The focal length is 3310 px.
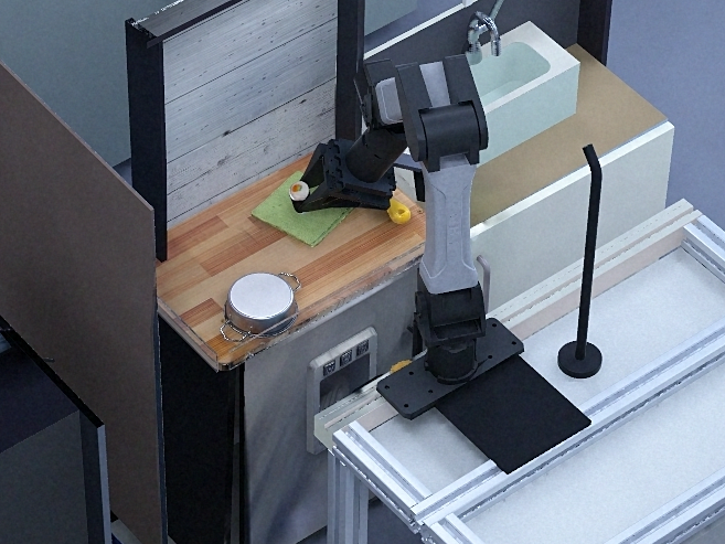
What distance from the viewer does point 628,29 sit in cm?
556.0

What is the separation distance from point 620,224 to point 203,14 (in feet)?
2.948

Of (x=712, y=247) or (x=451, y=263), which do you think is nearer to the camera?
(x=451, y=263)

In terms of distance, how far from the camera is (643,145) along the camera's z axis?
4741 millimetres

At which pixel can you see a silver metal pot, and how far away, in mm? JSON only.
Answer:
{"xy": [247, 300], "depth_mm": 4357}

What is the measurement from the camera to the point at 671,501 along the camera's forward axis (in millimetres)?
4173

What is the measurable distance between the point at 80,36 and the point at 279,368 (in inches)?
31.85

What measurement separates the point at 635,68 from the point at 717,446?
1.327m

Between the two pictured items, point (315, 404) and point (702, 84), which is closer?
point (315, 404)

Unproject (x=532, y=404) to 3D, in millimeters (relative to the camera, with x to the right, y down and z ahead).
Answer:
(219, 171, 4274)

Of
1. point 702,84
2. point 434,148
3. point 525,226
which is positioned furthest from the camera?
point 702,84

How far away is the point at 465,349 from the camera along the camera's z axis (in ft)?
13.935

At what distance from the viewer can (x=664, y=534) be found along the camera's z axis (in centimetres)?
413.6

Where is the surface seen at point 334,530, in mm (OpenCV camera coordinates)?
(-37, 342, 4388)

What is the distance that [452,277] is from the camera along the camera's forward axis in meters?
4.188

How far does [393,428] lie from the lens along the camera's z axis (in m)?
4.302

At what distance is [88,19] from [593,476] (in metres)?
1.217

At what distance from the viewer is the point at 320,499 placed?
15.471 feet
